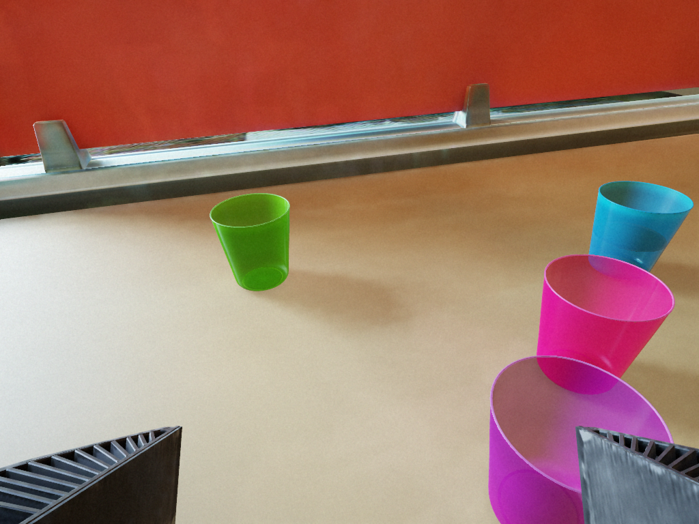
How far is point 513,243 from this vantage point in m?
0.493

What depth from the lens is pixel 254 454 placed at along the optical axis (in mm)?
273

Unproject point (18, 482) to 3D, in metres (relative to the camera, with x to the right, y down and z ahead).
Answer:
(-0.060, 0.040, 0.073)

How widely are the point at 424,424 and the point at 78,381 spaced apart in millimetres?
280

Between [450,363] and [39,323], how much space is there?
1.282ft

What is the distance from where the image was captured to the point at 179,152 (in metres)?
0.673

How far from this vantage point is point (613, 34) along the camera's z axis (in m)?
0.739

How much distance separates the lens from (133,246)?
1.703 feet

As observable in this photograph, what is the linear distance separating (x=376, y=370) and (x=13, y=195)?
2.006 ft

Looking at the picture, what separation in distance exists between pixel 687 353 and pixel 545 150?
56.5 cm

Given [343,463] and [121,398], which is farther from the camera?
[121,398]

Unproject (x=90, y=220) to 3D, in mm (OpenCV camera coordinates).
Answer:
(-377, -61, 590)

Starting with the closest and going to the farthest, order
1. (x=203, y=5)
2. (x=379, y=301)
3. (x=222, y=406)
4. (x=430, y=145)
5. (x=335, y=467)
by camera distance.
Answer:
(x=335, y=467) < (x=222, y=406) < (x=379, y=301) < (x=203, y=5) < (x=430, y=145)

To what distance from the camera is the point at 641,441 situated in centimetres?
9.9

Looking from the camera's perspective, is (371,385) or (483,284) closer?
(371,385)

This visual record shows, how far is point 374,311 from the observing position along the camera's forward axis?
0.394 m

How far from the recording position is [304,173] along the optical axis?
2.320 feet
